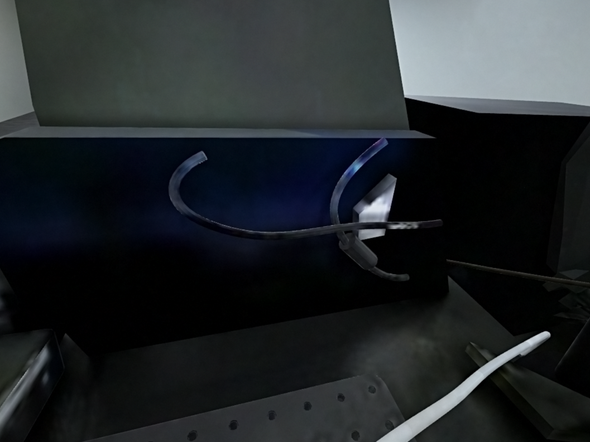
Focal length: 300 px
Question: checking depth order, pixel 241,285 or pixel 73,83 nearer the camera?
Answer: pixel 73,83

Question: Please give distance of pixel 246,335 from pixel 237,368. I need it in cm. Round it. Number only.
Answer: 3

Question: What's the z-distance of pixel 246,335 from the camera in cm? Round it. Number only.
Answer: 28

Question: Let me check the distance from pixel 586,330 to pixel 241,285. I need it in cm. Round it. Number only.
Answer: 27

Question: how far away is pixel 586,330 from the camera in this shot
I need it in cm. Round it. Number only.
Answer: 22

Question: How far is pixel 433,337 from me, looking through this camera in cm? Round it. Number only.
Answer: 28

Question: What is the direct line distance between pixel 433,337 and pixel 73,83 in cm? Round it. Number only.
Answer: 35

